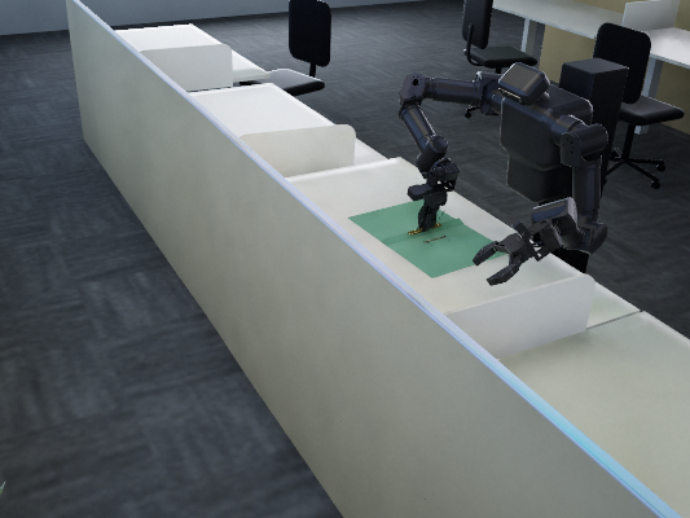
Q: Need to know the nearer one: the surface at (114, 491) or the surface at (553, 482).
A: surface at (553, 482)
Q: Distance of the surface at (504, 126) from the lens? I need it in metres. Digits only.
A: 2.74
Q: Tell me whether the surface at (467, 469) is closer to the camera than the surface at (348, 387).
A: Yes
